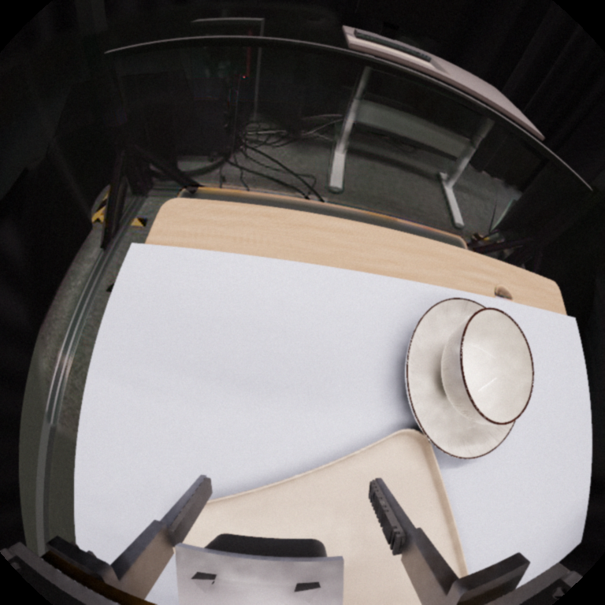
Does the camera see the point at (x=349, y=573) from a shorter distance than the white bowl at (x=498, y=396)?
Yes

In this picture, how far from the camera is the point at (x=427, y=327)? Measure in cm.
26.7 cm

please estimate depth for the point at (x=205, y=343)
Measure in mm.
245 mm

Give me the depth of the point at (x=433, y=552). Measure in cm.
5.8 cm

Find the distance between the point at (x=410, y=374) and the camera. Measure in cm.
23.9 cm

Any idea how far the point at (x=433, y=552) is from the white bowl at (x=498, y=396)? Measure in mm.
247 mm

